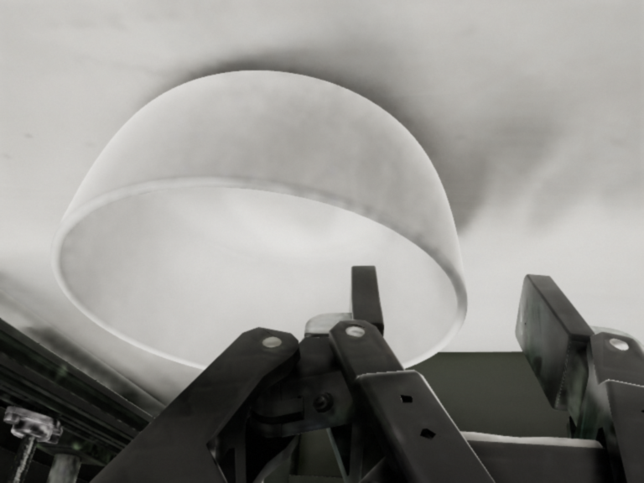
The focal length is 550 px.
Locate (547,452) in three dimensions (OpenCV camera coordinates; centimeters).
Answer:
(3.8, 3.5, 9.2)

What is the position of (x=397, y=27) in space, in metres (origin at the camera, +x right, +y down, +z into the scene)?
(0.019, -0.053, 0.136)

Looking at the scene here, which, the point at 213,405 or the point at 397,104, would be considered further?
the point at 397,104

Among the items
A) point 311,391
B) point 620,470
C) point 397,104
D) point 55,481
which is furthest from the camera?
point 55,481

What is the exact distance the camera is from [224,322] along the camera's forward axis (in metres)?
0.211

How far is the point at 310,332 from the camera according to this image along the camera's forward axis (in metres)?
0.132

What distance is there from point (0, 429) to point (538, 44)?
0.465 meters

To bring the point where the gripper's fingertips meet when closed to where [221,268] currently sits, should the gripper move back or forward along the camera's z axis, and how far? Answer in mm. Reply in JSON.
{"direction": "forward", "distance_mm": 48}

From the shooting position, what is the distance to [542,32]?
13.4 cm

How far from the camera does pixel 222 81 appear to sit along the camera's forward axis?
0.447 feet

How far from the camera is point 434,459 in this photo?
0.080m

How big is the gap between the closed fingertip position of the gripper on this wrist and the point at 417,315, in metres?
0.019

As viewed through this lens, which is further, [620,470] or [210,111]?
[210,111]

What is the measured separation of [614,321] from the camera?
25.2cm

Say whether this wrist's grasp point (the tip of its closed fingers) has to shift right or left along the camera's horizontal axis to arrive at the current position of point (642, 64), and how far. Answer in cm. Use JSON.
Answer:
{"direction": "right", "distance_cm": 4.3}

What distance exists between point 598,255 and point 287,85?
0.469ft

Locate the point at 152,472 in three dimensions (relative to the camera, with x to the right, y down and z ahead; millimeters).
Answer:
(-26, 35, 83)

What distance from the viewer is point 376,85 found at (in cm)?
15.1

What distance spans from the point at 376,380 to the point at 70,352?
0.298 m

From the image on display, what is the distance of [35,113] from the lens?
0.171 meters

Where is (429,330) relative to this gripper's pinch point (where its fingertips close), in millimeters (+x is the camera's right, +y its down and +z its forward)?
(-3, 12, 6)

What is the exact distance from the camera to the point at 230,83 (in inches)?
5.31

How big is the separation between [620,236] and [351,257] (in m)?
0.098

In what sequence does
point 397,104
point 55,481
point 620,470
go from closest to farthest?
1. point 620,470
2. point 397,104
3. point 55,481

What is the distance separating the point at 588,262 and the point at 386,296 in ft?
0.268

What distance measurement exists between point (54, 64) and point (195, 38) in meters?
0.044

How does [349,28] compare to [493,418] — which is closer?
[349,28]
